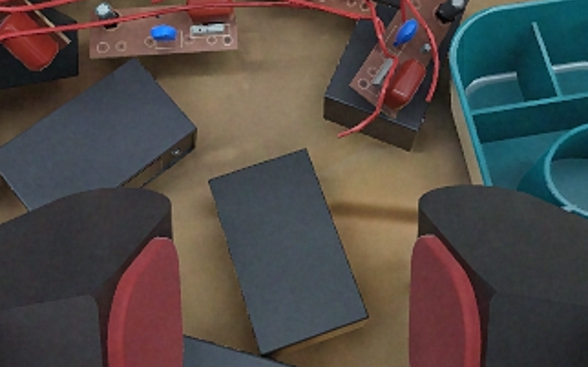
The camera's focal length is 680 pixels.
| viewer distance to the black battery @ [305, 271] | 17.6 cm |
| point [342, 22] distance to camera | 21.8 cm |
| point [504, 59] compared to point [48, 329], nearer | Point [48, 329] |
